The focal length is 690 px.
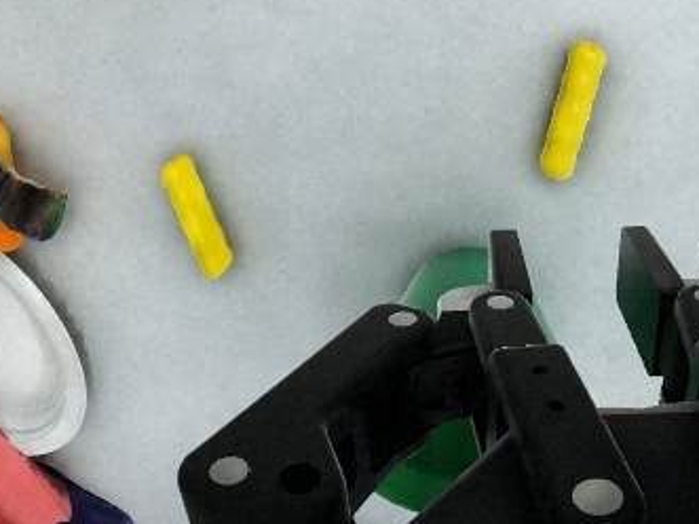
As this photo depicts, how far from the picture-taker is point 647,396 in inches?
11.68

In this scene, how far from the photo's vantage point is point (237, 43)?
0.816 feet

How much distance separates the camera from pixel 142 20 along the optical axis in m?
0.250

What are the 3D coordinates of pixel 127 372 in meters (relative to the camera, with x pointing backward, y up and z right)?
(-0.344, -0.058, -0.114)

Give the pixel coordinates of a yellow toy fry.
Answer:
(216, 252)

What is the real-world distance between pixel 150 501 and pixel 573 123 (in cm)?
32.6

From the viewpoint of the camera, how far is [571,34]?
22.5 cm

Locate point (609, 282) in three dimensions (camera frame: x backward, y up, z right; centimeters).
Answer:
(-27.1, -1.0, 10.6)

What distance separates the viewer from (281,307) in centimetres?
30.5

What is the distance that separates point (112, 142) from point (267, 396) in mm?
206

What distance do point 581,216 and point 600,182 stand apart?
1.6 centimetres

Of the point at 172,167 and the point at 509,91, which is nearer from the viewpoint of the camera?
the point at 509,91

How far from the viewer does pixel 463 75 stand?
24.0 centimetres

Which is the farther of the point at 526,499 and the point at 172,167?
the point at 172,167

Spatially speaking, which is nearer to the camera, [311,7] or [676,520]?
[676,520]

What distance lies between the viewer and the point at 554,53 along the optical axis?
230 mm

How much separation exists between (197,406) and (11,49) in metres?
0.194

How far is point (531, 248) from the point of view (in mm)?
269
